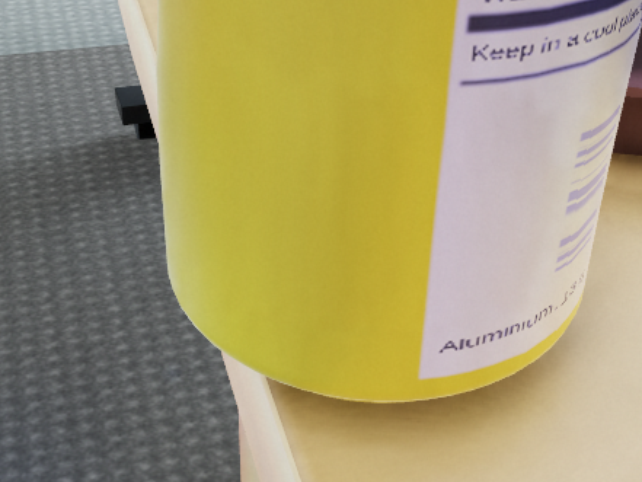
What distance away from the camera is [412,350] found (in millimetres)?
139

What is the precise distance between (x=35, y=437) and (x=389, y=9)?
1.151 metres

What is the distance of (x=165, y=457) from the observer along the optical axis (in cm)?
116.9

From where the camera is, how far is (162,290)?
1411 millimetres

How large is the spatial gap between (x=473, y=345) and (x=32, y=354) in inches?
48.23

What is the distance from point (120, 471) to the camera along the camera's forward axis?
1152 millimetres

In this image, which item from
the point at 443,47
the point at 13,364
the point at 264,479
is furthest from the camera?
the point at 13,364

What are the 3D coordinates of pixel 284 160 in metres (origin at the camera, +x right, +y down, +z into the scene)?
(-0.004, -0.009, 0.127)

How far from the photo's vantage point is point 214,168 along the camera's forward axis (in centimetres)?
13.4

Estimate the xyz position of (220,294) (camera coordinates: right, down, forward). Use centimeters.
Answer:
(-1.4, 0.7, 14.5)

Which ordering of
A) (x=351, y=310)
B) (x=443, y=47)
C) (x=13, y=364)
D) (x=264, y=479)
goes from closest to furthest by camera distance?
(x=443, y=47) → (x=351, y=310) → (x=264, y=479) → (x=13, y=364)

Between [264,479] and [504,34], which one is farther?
[264,479]

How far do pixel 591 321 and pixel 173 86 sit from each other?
0.259 feet

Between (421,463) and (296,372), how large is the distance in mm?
22

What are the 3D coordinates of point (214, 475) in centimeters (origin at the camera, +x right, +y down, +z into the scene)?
(-11.4, 25.1, 114.9)

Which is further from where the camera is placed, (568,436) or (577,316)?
(577,316)

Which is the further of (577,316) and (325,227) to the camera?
(577,316)

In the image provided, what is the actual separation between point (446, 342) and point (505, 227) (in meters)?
0.018

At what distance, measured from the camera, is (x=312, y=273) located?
0.134 meters

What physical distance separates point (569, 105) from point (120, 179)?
154.2cm

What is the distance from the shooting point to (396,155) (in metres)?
0.123

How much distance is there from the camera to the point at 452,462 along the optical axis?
147 mm

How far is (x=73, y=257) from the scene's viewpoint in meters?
1.467
